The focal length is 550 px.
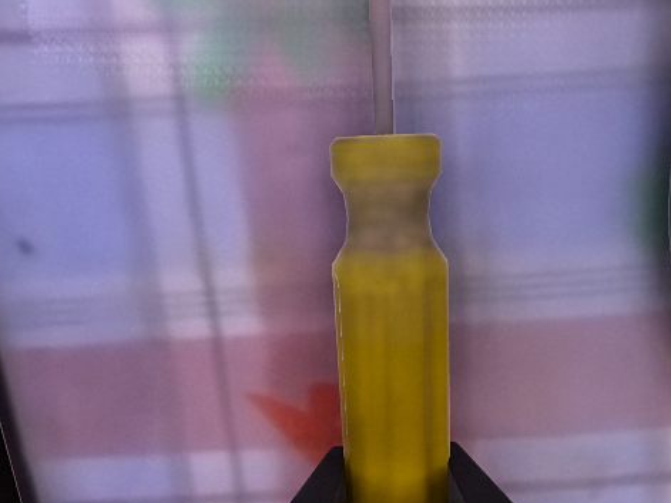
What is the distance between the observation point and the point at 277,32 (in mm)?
107

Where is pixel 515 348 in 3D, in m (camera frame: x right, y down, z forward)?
(0.038, 0.021, 0.114)

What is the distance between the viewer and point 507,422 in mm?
117

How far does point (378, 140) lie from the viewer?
0.264 feet

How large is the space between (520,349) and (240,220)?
0.065 m

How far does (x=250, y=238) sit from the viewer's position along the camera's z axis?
11.4 centimetres

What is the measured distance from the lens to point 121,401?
0.124m

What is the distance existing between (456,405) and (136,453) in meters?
0.073

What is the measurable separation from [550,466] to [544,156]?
0.069 metres

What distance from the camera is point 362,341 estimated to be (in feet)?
0.285

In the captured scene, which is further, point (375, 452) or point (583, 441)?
point (583, 441)

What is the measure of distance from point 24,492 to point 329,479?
0.087 meters

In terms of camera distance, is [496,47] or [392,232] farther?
[496,47]

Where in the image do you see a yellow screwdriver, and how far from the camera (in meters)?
[382, 221], 0.085 meters

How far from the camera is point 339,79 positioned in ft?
0.353

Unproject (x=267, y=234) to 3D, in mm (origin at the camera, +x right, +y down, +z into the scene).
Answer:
(-14, -3, 114)

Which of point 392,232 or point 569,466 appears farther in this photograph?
point 569,466

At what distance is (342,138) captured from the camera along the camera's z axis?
8.5 centimetres
